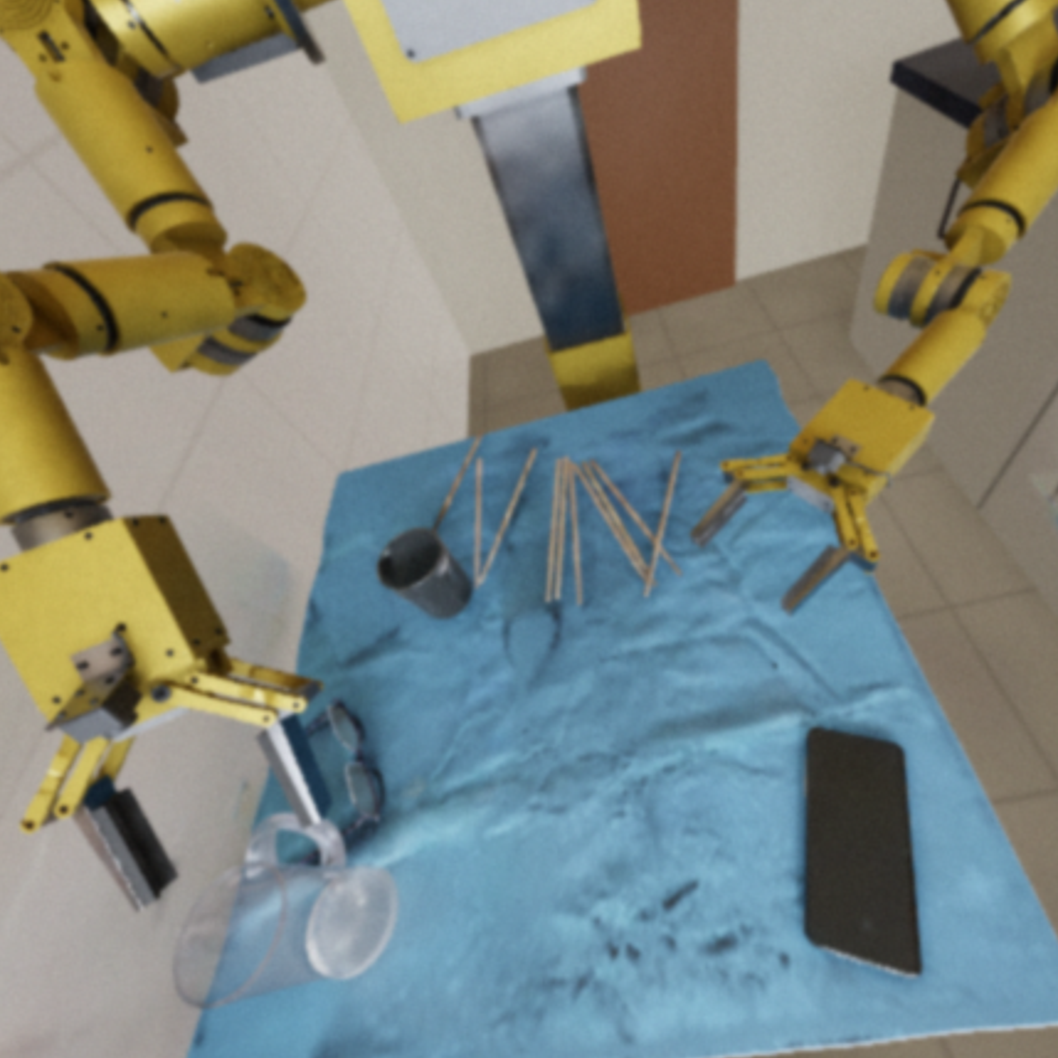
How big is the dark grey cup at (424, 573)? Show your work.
Real size ≈ 12.2 cm
Edges: (391, 540), (462, 611)
Size in pixels = √((462 − 391)² + (611 − 540)²) = 100 px
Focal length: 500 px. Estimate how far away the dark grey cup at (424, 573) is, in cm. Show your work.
Depth = focal length × real size ÷ size in pixels = 500 × 12.2 ÷ 100 = 61.0 cm
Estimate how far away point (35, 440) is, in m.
0.277
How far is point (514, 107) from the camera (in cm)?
62.2
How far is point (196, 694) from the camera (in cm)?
29.7
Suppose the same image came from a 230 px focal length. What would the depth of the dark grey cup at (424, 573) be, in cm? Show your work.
Depth = focal length × real size ÷ size in pixels = 230 × 12.2 ÷ 100 = 28.1 cm
